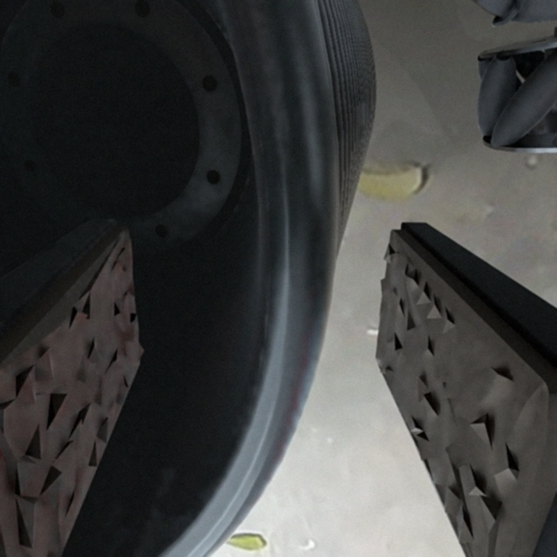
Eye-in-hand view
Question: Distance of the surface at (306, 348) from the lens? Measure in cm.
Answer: 9.1cm or so.

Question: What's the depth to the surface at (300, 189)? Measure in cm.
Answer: It's roughly 7.8cm from the lens.

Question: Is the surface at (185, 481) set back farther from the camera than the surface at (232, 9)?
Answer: yes

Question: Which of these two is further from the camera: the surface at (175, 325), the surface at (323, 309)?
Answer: The surface at (175, 325), it's more distant.

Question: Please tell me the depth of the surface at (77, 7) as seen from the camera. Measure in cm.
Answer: That's 25.9cm.

